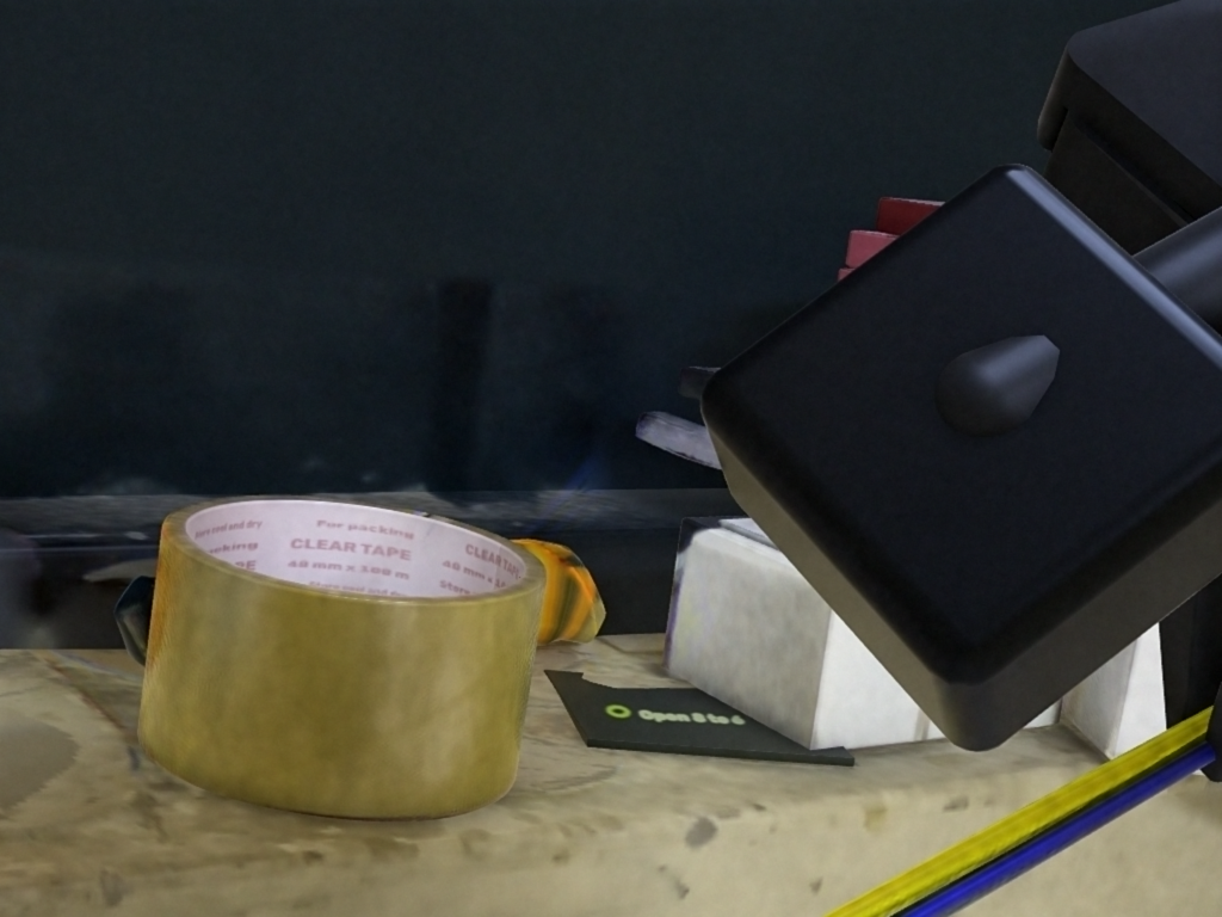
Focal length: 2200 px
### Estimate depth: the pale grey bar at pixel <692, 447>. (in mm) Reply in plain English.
Seen from the camera, the pale grey bar at pixel <692, 447> lies at a depth of 678 mm.

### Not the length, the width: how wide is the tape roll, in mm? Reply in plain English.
Edge to edge, the tape roll spans 85 mm.

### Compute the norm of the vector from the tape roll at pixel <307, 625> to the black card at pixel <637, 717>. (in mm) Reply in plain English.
Measured point to point, the tape roll at pixel <307, 625> and the black card at pixel <637, 717> are 136 mm apart.

